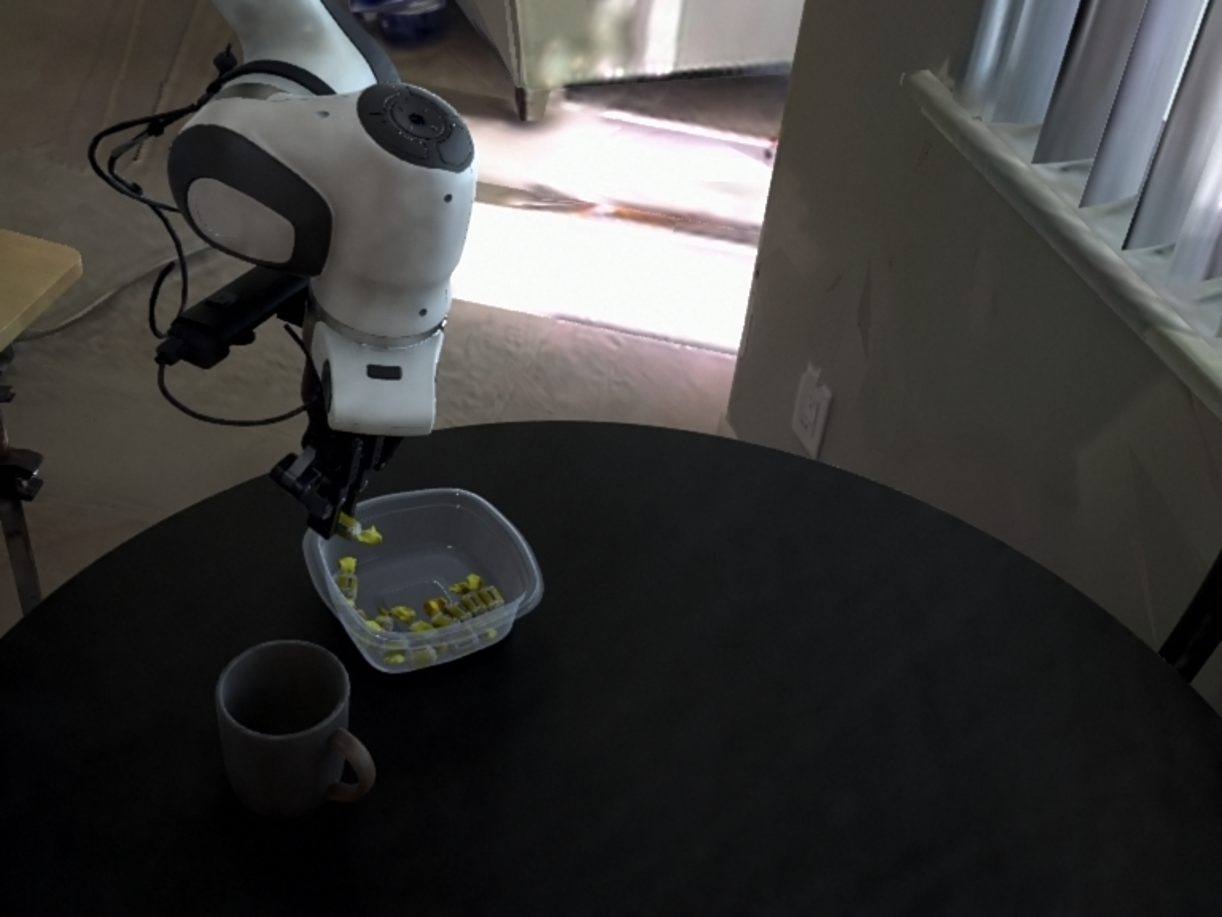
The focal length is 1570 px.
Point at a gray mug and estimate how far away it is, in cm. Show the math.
Location: (288, 714)
Edge pixels: (263, 643), (313, 813)
Span in the image = √((313 - 263)² + (813 - 643)²) = 177 px
True span ≈ 12.5 cm
Distance = focal length × true span / span in the image = 1570 × 12.5 / 177 = 110.9 cm
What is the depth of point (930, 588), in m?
1.374
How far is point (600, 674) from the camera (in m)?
1.256
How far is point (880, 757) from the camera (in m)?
1.223
